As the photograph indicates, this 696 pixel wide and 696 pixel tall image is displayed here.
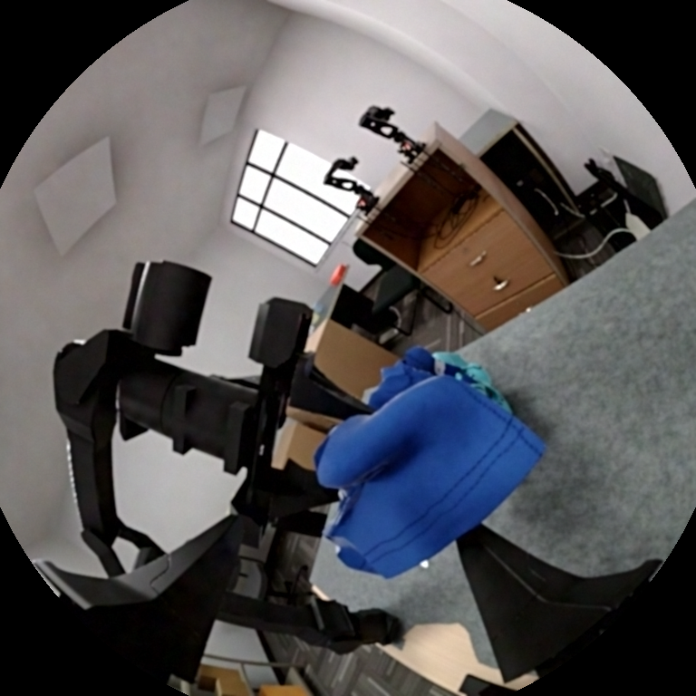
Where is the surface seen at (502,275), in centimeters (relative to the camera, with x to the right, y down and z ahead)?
(69.5, -32.4, 101.6)

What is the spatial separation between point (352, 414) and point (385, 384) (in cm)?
9.5

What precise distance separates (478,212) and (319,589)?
138.9 centimetres

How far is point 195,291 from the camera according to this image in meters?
0.163

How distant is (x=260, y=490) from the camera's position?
15.6cm

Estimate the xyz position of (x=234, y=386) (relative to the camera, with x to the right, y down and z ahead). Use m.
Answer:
(-0.079, 0.027, 0.170)

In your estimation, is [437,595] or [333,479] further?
[437,595]

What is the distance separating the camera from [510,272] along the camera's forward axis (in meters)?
0.983

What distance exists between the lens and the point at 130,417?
14.8 cm

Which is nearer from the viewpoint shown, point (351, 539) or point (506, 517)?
point (351, 539)

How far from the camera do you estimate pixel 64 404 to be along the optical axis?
0.384 feet

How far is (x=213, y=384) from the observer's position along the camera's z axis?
0.163m

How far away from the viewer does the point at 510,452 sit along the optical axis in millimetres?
64

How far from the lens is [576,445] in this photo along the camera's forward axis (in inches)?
8.80

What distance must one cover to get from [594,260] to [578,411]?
4.150ft

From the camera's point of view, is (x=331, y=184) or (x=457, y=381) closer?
(x=457, y=381)

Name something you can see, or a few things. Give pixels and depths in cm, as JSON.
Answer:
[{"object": "wooden furniture", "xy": [486, 297], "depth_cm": 115.7}, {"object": "chair", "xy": [391, 294], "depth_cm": 195.2}, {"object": "blue shirt", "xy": [409, 466], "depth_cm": 9.2}]

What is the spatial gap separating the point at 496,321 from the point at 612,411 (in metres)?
1.177
